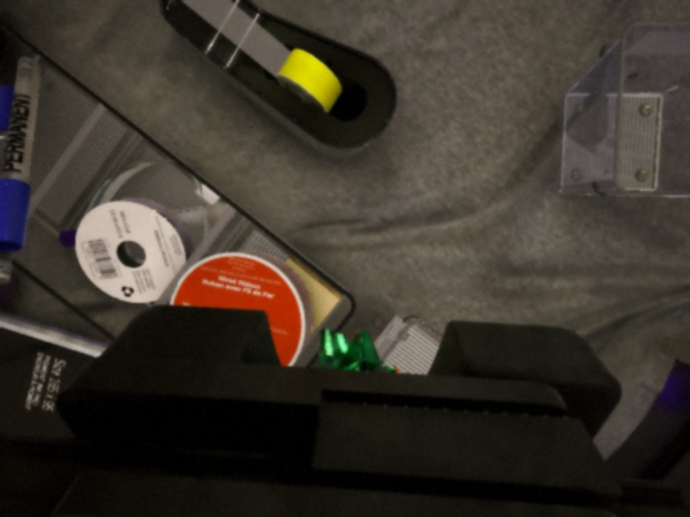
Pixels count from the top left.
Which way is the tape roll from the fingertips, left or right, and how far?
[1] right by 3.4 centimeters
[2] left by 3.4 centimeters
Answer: 2
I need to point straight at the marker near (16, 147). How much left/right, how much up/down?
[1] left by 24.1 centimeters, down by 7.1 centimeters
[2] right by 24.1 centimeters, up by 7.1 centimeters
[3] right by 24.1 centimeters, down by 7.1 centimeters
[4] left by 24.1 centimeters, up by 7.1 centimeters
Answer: 4
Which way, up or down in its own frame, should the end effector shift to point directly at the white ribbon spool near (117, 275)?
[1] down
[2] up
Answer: 1
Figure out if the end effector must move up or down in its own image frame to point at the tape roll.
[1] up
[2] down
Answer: 1
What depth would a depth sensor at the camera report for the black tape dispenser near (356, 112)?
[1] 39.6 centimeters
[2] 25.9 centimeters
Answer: 2
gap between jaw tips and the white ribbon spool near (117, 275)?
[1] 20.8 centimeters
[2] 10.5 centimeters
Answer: 1
